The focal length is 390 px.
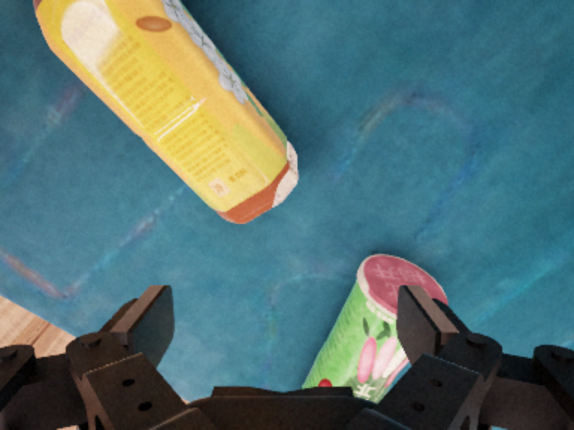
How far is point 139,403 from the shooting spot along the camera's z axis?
7.2 centimetres

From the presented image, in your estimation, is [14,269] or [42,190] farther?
[14,269]

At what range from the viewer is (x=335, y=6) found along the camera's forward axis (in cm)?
23.6

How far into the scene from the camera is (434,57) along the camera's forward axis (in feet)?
0.81

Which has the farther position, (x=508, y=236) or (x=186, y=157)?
(x=508, y=236)

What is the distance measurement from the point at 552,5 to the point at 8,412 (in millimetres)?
309

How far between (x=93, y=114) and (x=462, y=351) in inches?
11.17

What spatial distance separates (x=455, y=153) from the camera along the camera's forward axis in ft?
0.90

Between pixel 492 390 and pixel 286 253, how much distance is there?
23.8 cm

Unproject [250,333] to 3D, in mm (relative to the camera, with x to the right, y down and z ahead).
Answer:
(-36, 116, 379)

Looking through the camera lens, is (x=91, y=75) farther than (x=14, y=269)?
No

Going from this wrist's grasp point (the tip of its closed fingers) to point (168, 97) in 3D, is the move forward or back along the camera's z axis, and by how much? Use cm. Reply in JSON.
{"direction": "forward", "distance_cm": 4.5}

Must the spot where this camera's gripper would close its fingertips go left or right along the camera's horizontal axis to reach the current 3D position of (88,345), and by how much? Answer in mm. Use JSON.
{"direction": "left", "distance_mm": 50}

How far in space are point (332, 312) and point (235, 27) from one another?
0.25m

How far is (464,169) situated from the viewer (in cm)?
27.9

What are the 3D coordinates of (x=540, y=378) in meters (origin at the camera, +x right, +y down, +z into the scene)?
(0.061, 0.039, 0.093)

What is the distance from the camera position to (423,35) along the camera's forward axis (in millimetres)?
240

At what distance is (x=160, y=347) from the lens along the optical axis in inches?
5.24

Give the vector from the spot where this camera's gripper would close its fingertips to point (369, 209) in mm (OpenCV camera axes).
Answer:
(65, -38, 149)

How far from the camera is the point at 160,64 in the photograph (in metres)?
0.19

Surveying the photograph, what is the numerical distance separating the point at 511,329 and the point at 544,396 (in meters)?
0.30

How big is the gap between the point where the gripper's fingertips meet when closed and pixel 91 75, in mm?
146

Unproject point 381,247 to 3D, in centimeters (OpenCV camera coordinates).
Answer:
(7.8, 2.6, 31.7)

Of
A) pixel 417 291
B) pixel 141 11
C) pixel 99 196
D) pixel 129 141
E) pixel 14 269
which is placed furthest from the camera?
pixel 14 269

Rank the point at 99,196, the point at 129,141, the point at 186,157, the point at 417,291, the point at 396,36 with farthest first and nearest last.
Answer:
1. the point at 99,196
2. the point at 129,141
3. the point at 396,36
4. the point at 186,157
5. the point at 417,291

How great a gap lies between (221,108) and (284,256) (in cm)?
15.7

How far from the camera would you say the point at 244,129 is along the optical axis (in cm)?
21.7
